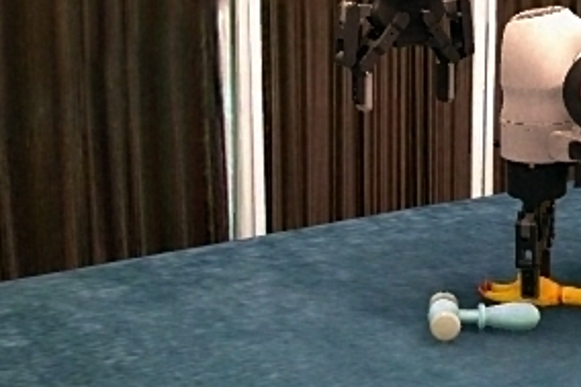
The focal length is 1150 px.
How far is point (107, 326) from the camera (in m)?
1.332
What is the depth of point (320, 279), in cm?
149.0
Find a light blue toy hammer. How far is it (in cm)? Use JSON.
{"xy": [512, 316], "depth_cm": 131.0}
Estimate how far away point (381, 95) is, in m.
1.892
